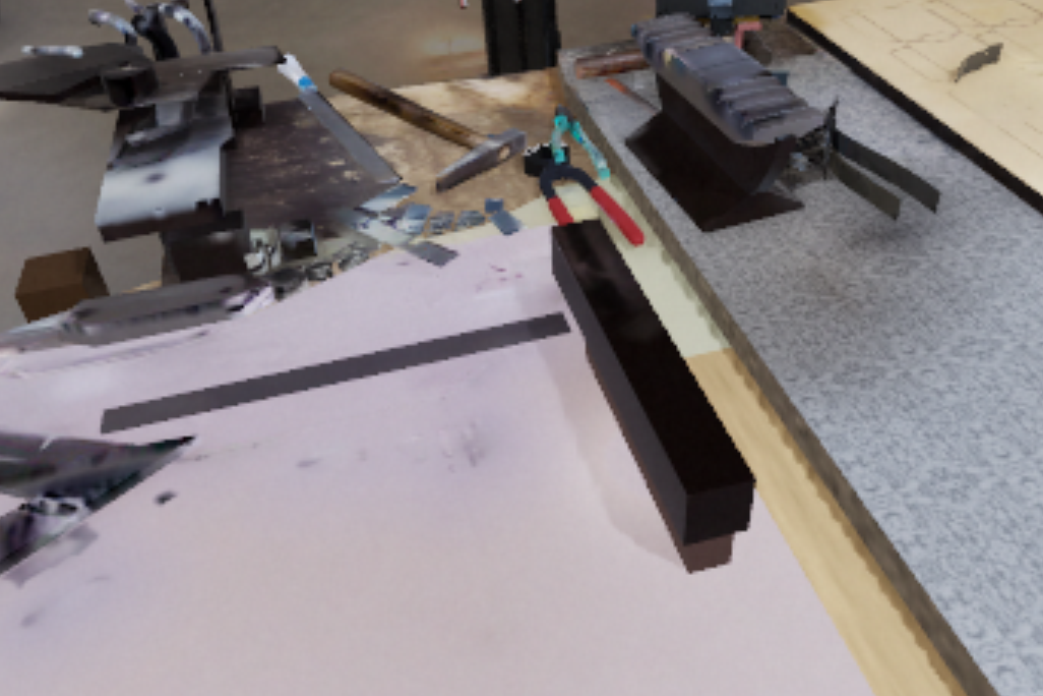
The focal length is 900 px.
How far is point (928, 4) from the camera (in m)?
1.19
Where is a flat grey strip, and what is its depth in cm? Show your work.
Location: (297, 377)
Edge pixels: (100, 422), (566, 321)
Span in pixels = sqrt((566 - 100)**2 + (422 - 321)**2) = 477 px
Physical span ~ 40.8 cm
Depth = focal length * physical span / span in pixels = 900 * 40.8 / 477 = 77.0 cm
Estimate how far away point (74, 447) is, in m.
0.73
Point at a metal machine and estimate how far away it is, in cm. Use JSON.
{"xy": [190, 141], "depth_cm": 95.4}
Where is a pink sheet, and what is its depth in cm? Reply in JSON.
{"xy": [385, 554], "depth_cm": 63.5}
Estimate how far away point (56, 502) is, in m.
0.68
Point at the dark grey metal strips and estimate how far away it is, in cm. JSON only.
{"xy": [56, 483], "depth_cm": 69.8}
